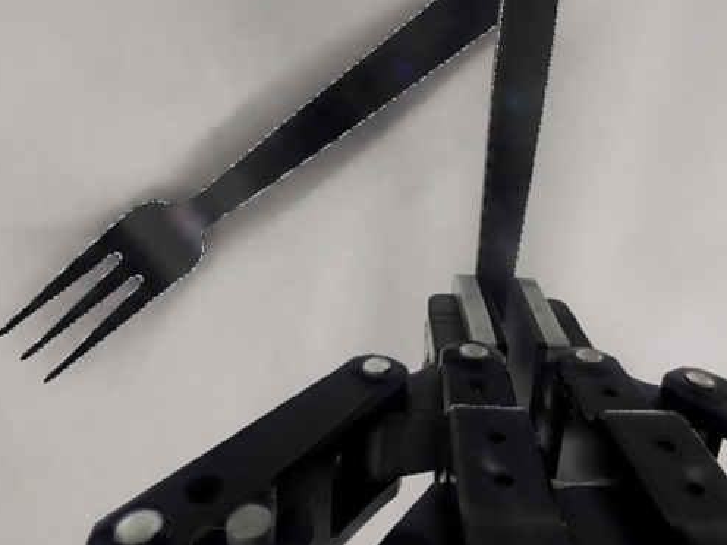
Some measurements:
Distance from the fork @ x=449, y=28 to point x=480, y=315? About 0.081 meters.
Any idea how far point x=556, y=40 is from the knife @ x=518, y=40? About 0.048 meters.
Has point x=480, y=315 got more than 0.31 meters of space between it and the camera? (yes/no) No.
